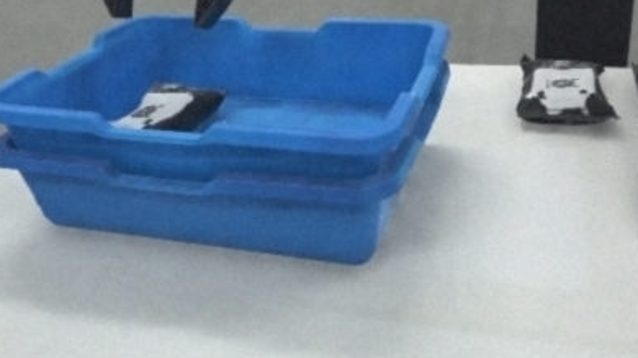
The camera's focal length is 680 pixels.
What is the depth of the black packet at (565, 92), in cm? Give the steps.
Physical size ≈ 7.7 cm
Opposite edges: (521, 88), (606, 96)
Apparent size = sqrt((606 - 521)^2 + (96 - 88)^2) = 85 px
Depth = focal length * physical size / apparent size = 680 * 7.7 / 85 = 61.6 cm
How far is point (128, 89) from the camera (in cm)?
64.2
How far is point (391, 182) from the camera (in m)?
0.409
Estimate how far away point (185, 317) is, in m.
0.432
